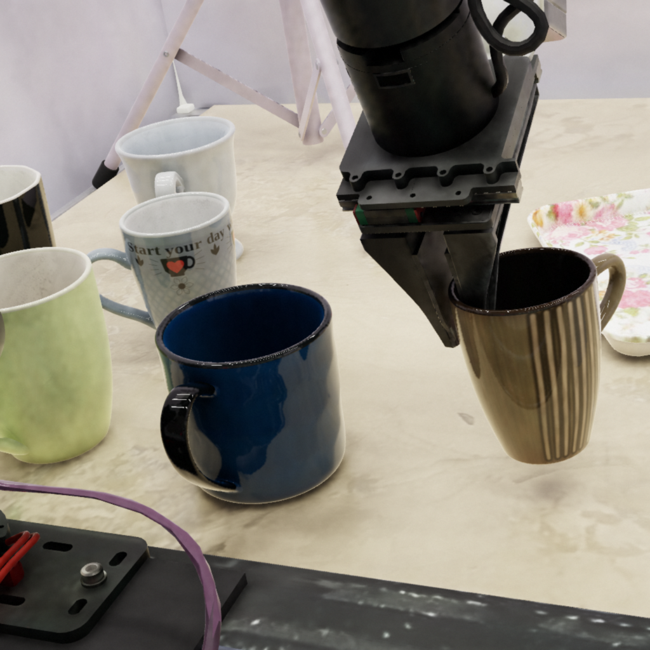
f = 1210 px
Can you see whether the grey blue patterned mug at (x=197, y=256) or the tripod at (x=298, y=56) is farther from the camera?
The tripod.
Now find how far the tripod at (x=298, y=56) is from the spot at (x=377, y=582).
Around 597 mm.
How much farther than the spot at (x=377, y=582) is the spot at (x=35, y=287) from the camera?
Around 158 mm.
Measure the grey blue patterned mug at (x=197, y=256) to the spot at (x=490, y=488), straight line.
Around 239 mm.
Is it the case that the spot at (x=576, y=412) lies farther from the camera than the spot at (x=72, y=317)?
No.
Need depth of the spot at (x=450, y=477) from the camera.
Around 611 mm.
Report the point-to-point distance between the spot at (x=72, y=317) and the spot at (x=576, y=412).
Around 266 mm.
